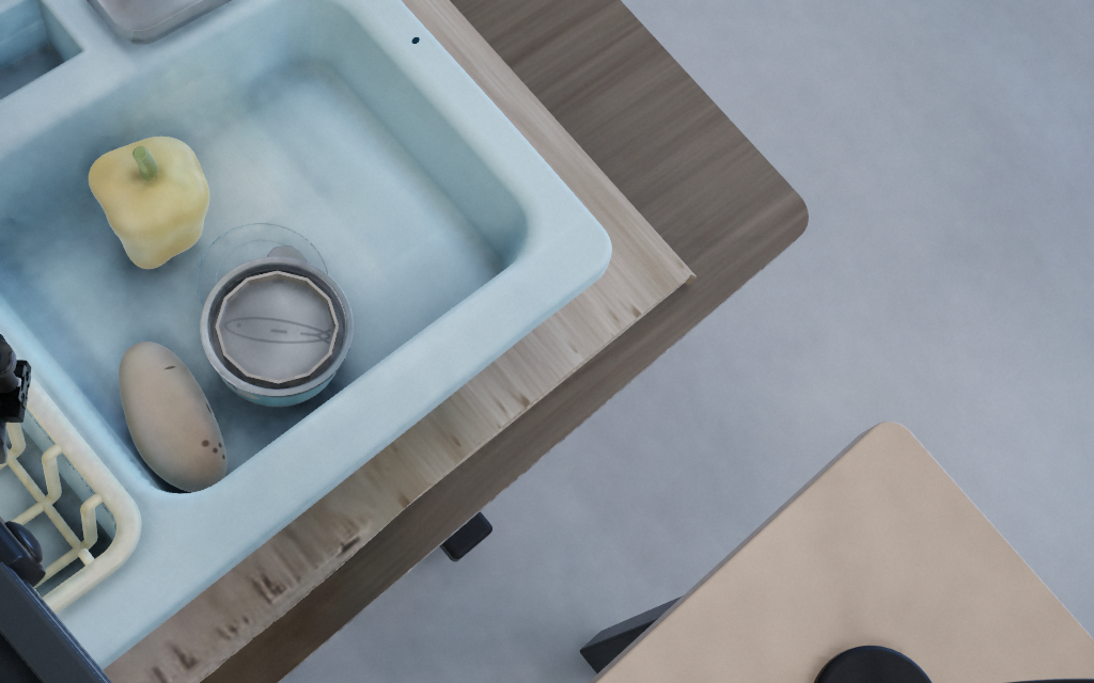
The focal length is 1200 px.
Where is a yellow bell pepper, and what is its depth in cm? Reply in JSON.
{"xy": [156, 208], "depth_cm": 50.6}
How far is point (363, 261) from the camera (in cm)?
58.1
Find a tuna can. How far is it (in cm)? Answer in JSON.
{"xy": [322, 362], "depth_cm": 52.7}
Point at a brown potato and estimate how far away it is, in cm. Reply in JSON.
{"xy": [169, 387], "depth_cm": 50.9}
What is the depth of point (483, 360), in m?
0.519
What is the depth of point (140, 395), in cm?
50.6
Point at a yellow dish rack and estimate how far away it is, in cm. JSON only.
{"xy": [125, 529], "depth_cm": 45.7}
